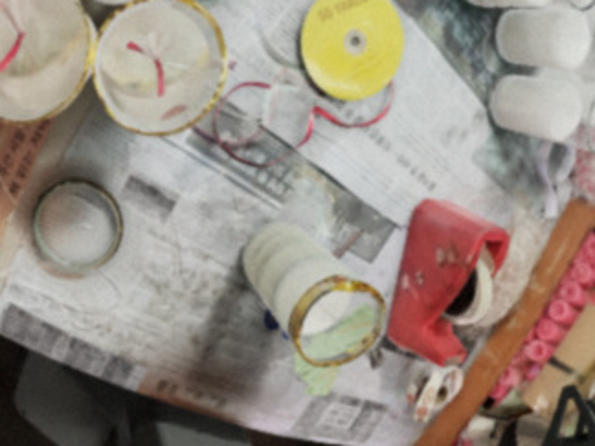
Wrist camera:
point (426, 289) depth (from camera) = 51.8 centimeters.
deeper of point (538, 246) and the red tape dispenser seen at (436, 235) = Point (538, 246).
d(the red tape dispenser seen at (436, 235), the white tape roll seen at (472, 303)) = 8.9 centimeters.
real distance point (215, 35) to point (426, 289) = 38.6 centimeters.
